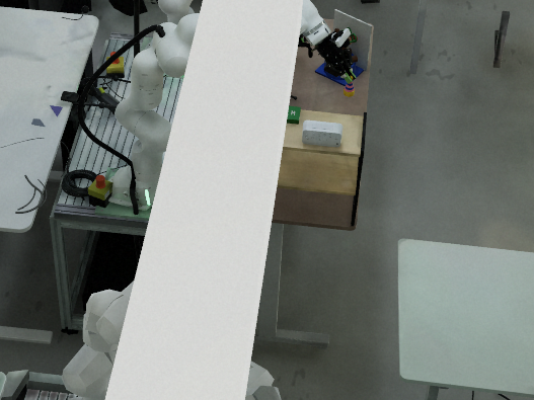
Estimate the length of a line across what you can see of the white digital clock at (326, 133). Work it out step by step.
Actual size ~ 13.4 cm
Opposite edges: (302, 131), (342, 135)
Size in the image = sqrt((342 - 302)**2 + (135 - 131)**2) = 40 px
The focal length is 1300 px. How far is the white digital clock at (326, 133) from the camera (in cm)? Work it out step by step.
Distance = focal length * actual size / size in the image = 1300 * 13.4 / 40 = 435.5 cm
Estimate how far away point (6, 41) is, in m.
5.295
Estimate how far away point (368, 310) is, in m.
5.445
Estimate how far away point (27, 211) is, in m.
4.605
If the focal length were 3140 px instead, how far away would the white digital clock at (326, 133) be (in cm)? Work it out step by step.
Distance = focal length * actual size / size in the image = 3140 * 13.4 / 40 = 1051.9 cm
